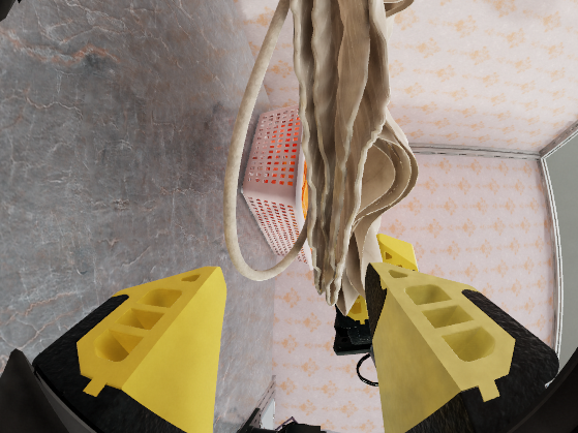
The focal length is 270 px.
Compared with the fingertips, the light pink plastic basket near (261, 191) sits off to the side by six centimetres to the left.
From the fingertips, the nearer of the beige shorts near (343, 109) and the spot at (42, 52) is the beige shorts near (343, 109).
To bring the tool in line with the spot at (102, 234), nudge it left.
